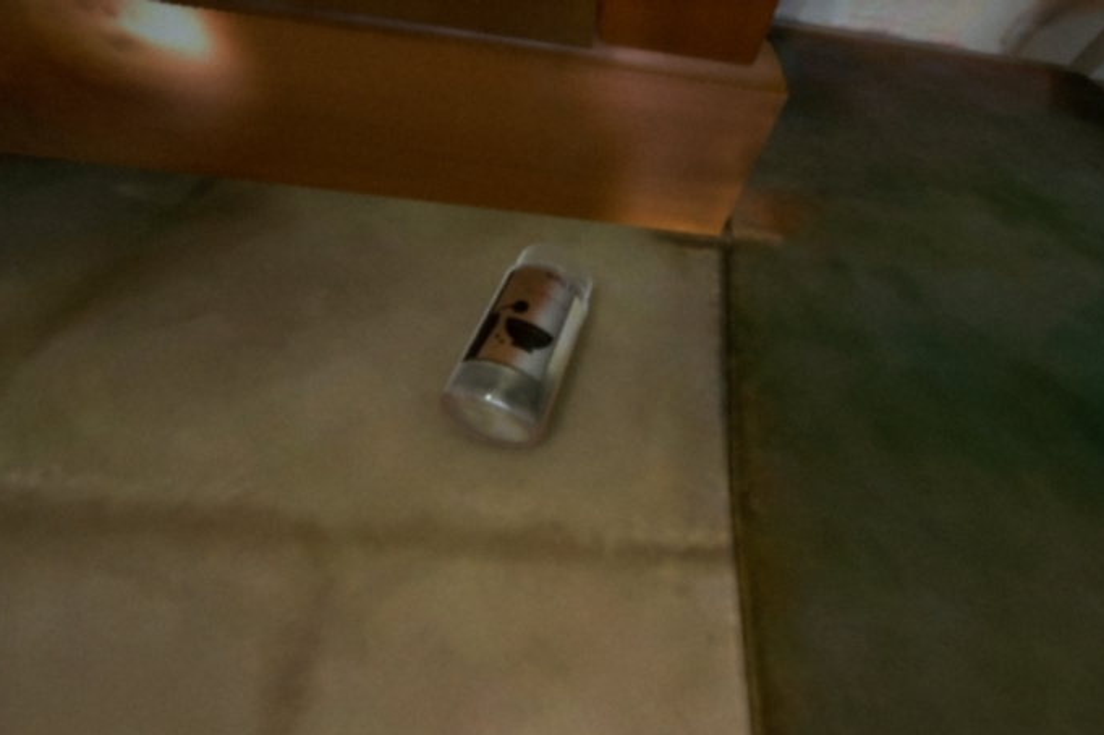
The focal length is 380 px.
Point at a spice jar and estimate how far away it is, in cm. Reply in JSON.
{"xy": [505, 382], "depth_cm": 13.7}
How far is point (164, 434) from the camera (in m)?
0.156
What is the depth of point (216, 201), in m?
0.228
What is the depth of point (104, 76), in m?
0.193
